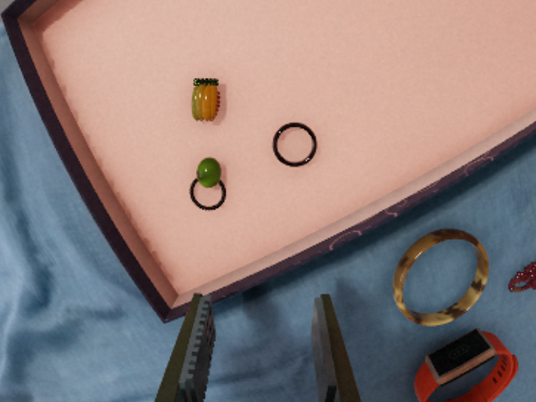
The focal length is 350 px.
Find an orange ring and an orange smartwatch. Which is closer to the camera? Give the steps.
Orange ring: at (205, 89), depth ≈ 15.8 cm
Orange smartwatch: at (483, 342), depth ≈ 18.0 cm
Depths: 15.8 < 18.0
Answer: orange ring
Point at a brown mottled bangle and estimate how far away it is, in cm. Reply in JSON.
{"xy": [465, 305], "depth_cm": 18.3}
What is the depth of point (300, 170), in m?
0.17
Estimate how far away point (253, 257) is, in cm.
18.5
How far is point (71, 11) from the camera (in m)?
0.16
